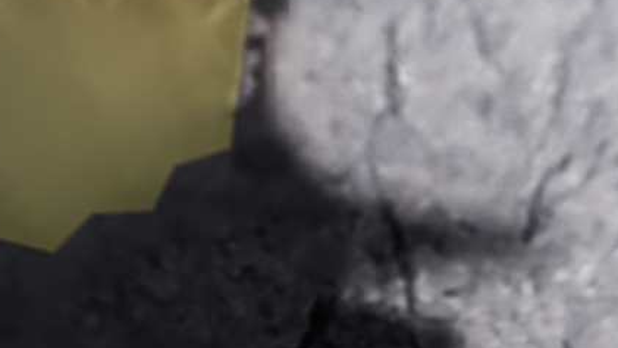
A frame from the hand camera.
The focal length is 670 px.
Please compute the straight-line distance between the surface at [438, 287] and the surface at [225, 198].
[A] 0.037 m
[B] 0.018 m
A
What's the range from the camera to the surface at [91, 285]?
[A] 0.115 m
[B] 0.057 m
A
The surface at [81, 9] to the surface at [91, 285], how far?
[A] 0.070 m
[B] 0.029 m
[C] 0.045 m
C
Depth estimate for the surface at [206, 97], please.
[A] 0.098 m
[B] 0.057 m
A
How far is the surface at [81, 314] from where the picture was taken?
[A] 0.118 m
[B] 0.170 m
A
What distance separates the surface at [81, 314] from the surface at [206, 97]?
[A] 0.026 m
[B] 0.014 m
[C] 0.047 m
C
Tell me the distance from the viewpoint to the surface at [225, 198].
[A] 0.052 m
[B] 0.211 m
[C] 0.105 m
C
